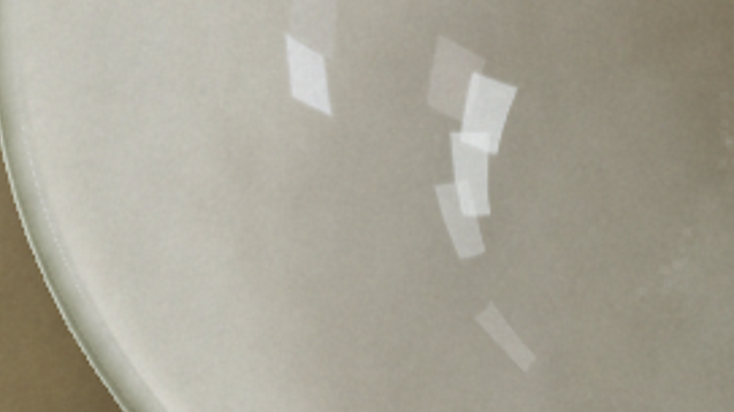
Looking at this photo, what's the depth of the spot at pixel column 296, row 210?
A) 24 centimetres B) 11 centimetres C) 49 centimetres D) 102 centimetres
C) 49 centimetres

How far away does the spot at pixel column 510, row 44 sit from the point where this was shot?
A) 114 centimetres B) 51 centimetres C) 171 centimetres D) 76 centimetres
B) 51 centimetres

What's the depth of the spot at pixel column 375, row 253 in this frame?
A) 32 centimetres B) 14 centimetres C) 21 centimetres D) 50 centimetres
D) 50 centimetres

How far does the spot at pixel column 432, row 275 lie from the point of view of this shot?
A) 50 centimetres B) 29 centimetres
A) 50 centimetres

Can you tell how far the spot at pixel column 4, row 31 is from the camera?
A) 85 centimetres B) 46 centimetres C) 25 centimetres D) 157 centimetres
B) 46 centimetres

